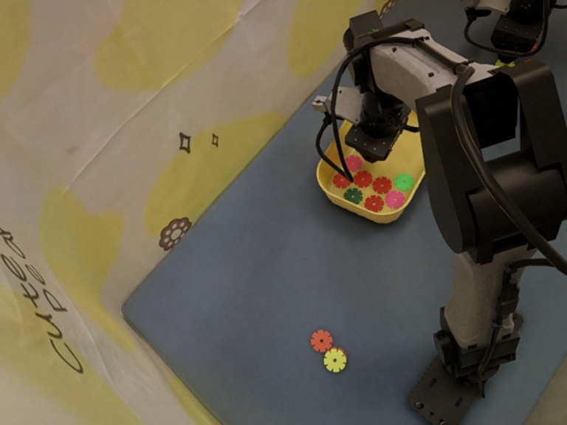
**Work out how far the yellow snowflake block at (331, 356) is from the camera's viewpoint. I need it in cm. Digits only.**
68.2

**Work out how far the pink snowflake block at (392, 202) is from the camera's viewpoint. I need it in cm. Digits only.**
76.3

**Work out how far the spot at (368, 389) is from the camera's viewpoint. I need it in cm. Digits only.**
65.8

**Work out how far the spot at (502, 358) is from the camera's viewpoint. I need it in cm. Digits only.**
56.4

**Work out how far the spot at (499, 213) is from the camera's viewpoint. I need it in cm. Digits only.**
32.6

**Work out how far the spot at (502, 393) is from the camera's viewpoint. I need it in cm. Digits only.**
62.4

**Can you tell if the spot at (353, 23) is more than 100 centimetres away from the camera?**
No

